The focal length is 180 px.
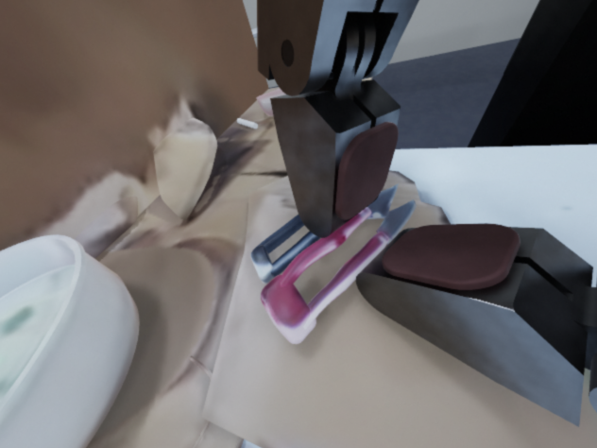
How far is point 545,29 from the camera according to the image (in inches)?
10.11

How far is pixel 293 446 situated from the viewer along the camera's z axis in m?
0.060

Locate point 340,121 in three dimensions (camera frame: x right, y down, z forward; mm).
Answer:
(12, -28, 50)

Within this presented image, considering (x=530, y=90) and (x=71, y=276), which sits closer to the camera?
(x=71, y=276)

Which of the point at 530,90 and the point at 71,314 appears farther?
the point at 530,90

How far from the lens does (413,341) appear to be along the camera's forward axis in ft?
0.238

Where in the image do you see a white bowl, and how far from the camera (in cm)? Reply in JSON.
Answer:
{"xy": [91, 366], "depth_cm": 6.8}

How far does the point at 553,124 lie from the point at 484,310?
45.6 centimetres

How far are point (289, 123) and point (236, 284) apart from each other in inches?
3.20

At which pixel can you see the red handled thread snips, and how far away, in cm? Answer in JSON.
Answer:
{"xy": [292, 327], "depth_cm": 6.2}

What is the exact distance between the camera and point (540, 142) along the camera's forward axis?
0.300 m

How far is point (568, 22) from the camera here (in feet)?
0.739

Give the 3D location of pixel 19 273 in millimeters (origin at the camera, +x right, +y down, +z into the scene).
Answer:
(-158, 28, 106)

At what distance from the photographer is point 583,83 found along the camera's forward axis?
239 mm

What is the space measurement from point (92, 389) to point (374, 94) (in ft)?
0.471

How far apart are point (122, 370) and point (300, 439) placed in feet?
0.269

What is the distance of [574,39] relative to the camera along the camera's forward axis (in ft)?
0.718

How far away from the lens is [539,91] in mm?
261

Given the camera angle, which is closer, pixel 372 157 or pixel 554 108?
pixel 372 157
